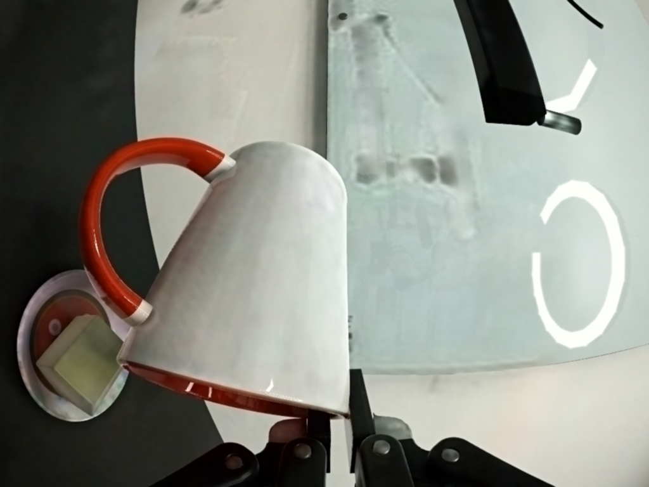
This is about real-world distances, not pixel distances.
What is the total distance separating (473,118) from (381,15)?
0.340m

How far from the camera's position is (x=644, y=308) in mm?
449

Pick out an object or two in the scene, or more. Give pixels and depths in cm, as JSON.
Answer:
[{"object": "white mug", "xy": [258, 231], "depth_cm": 9.7}, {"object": "beige block", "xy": [78, 348], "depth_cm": 10.0}]

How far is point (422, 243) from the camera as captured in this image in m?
0.558

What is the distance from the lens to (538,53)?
19.68 inches

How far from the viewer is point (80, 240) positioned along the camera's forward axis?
0.234ft

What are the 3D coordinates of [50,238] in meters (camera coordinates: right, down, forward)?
(-0.150, -0.003, 0.114)

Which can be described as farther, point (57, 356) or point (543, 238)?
point (543, 238)

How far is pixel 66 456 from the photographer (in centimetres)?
9.6

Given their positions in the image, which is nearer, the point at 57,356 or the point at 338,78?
the point at 57,356

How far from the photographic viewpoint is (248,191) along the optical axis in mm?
109

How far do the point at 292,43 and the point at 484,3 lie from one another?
678 mm

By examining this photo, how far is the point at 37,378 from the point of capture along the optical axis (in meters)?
0.090

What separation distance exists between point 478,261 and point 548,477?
0.763 meters

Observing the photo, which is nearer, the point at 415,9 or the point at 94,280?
the point at 94,280

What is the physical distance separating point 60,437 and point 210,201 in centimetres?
17.0

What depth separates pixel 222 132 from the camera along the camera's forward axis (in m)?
0.664

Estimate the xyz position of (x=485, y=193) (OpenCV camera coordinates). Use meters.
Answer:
(0.325, -0.101, 0.536)
